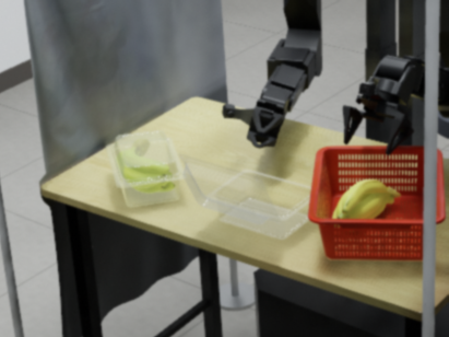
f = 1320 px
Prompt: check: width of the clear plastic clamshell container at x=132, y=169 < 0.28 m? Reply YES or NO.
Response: YES

